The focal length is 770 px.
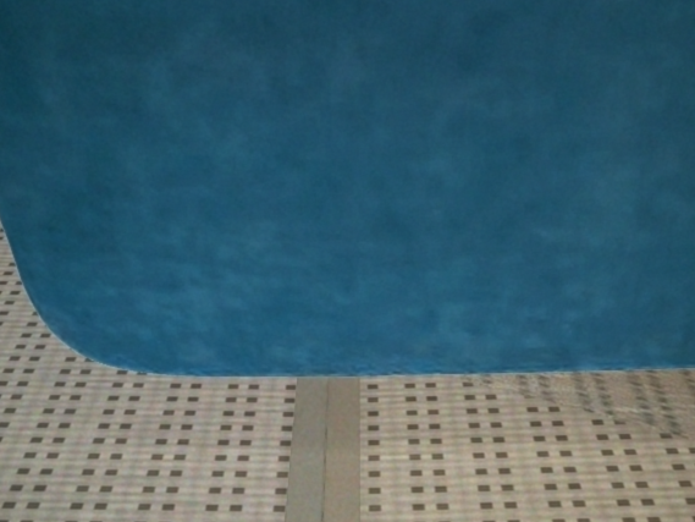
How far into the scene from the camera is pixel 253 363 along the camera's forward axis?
1.373 ft

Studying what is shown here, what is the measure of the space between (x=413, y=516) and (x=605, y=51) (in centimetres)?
50.2

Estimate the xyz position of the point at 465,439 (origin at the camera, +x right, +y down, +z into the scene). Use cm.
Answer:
(11.8, 17.7, 77.0)

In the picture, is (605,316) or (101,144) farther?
(605,316)

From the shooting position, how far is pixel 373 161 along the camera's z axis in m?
0.345

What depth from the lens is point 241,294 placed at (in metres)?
0.390

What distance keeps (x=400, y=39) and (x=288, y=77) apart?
4.8 centimetres

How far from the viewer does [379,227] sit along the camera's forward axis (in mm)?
366

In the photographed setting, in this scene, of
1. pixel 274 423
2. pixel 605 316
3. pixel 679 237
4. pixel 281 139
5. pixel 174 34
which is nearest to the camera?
pixel 174 34

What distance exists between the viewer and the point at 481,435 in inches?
30.44

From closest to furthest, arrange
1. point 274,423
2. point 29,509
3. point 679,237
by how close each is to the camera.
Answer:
point 679,237 → point 29,509 → point 274,423

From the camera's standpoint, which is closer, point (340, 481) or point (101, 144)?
point (101, 144)

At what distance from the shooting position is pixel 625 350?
1.354ft

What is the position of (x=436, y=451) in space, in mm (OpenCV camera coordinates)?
(87, 187, 760)

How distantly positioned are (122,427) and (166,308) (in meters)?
0.436

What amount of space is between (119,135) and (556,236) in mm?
206

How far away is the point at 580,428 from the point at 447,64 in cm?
55.6

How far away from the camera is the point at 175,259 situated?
0.377 metres

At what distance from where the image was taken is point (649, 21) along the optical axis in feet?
1.007

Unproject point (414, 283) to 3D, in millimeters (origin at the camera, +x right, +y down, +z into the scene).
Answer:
(33, 11, 385)

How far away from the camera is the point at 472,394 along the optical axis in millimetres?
818

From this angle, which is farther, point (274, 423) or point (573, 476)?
point (274, 423)

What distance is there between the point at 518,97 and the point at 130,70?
162 millimetres
